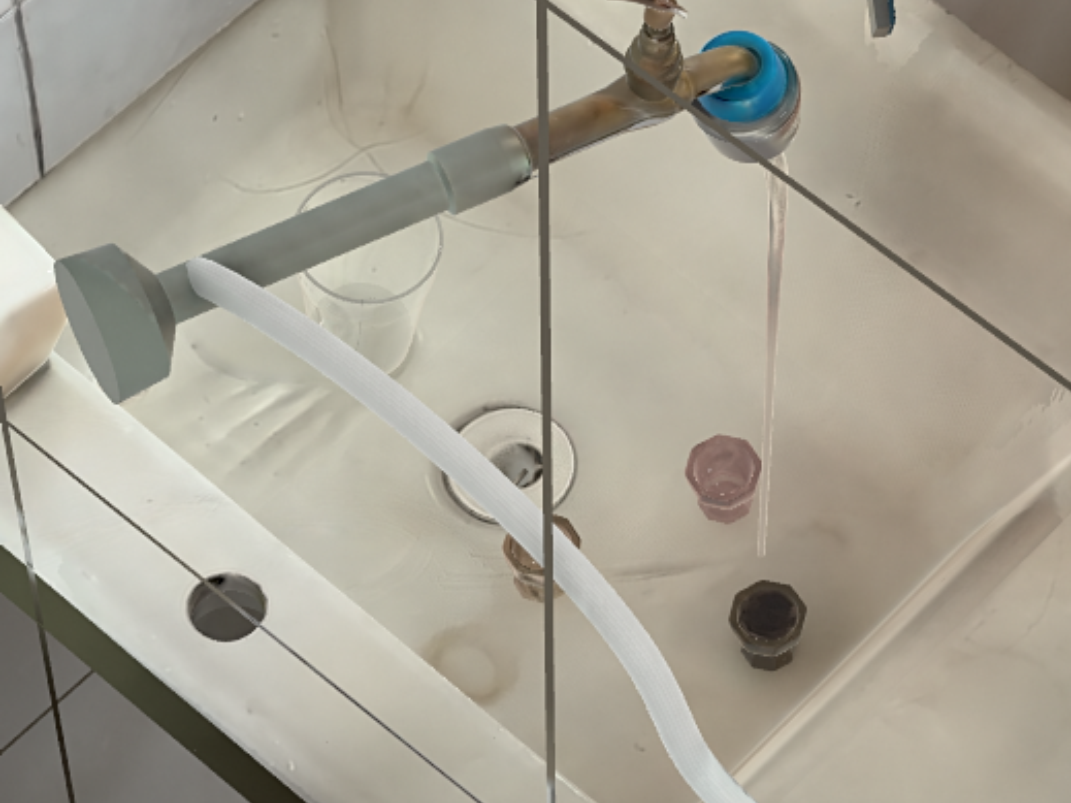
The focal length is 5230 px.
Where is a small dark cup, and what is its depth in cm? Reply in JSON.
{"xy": [754, 609], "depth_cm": 237.1}
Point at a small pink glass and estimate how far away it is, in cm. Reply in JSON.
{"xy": [723, 461], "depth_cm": 242.8}
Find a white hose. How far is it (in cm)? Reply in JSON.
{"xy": [252, 308], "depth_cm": 197.0}
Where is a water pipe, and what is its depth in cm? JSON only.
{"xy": [419, 186], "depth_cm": 202.8}
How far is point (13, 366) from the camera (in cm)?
228.9
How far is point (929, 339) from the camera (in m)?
2.400
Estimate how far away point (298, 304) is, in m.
2.488
